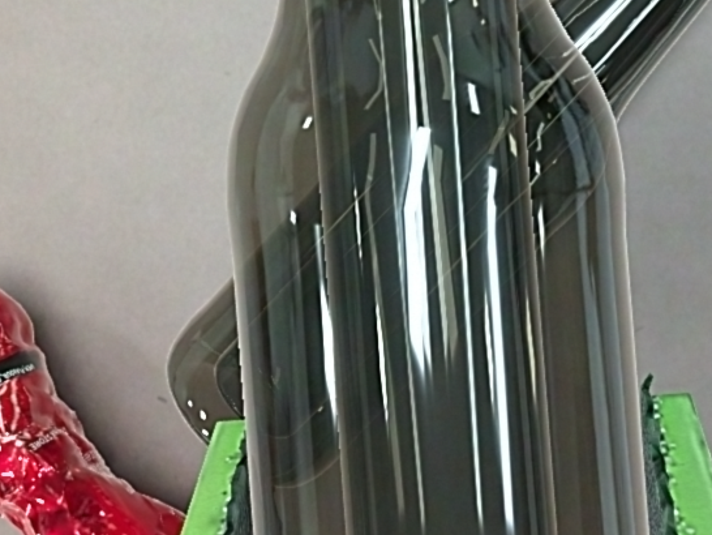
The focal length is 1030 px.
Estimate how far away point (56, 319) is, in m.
0.306
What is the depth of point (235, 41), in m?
0.295
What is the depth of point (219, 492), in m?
0.130
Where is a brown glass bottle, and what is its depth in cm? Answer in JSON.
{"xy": [382, 67], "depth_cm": 11.6}
